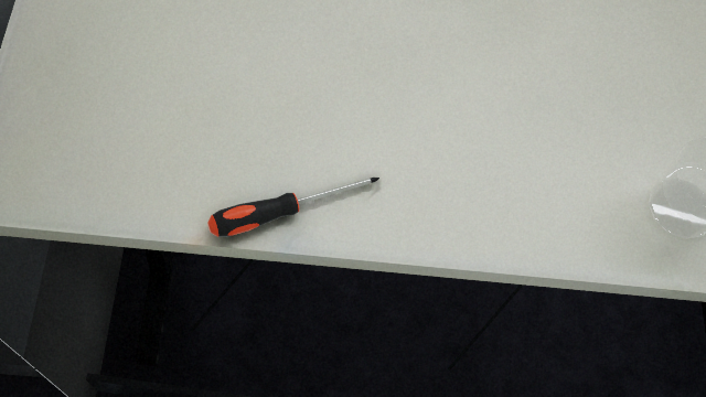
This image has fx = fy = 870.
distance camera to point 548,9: 1.04 m.
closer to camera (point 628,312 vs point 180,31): Point 180,31.
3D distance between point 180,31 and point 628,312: 1.11 m.
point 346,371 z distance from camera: 1.58 m.
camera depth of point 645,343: 1.67 m.
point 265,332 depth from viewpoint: 1.60 m.
